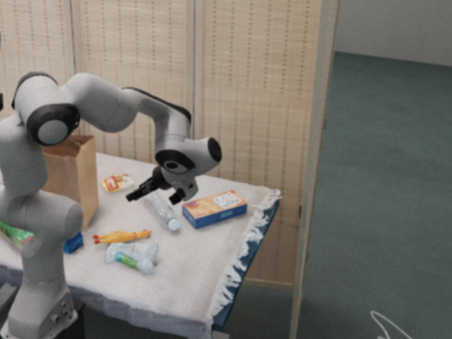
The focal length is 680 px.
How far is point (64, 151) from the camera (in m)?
2.317
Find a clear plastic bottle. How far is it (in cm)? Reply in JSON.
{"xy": [162, 211], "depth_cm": 225.9}
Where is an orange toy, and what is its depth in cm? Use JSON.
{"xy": [115, 236], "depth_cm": 217.7}
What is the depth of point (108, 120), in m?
1.623
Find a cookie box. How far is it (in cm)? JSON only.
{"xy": [202, 216], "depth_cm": 224.9}
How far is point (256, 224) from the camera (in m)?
2.282
